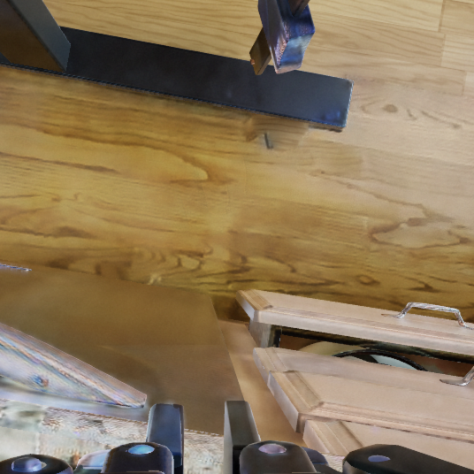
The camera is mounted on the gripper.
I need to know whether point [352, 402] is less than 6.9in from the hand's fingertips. no
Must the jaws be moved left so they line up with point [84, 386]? yes
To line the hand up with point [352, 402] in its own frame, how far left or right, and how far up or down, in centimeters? 10.8cm to the right, 7.1cm down
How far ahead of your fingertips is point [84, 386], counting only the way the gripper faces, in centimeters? 16.4cm
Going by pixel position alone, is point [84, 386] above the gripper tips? yes
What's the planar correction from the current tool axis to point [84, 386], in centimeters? 5.5cm to the left, 2.6cm down
